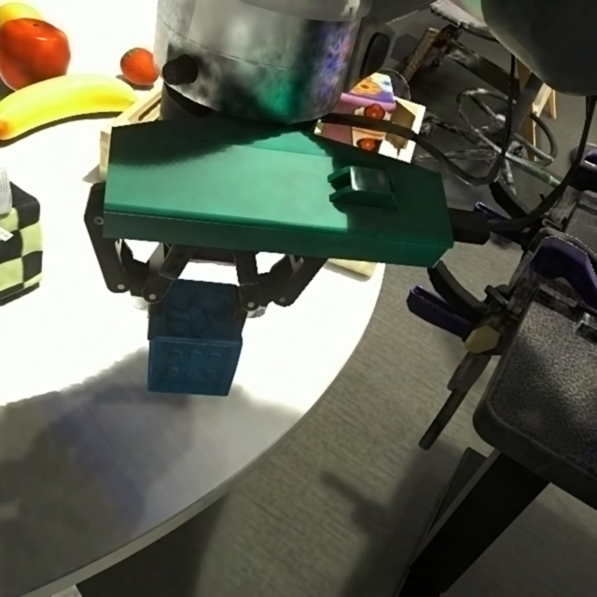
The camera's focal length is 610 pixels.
What's the z-distance of the blue block @ [203, 335] from the camera? Answer: Approx. 0.370 m.
Please report the distance between the lens and the small red fruit @ [131, 66]. Answer: Approx. 0.711 m.
Distance of the spot at [32, 241] from the lens? Answer: Approx. 0.433 m.
Judging from the image, how far is the blue block @ [203, 335] from the yellow banana @ [116, 93]? Answer: Approx. 0.397 m.
Which one is more in the foreground, the spot at [144, 133] or the yellow banana @ [116, 93]? Answer: The spot at [144, 133].
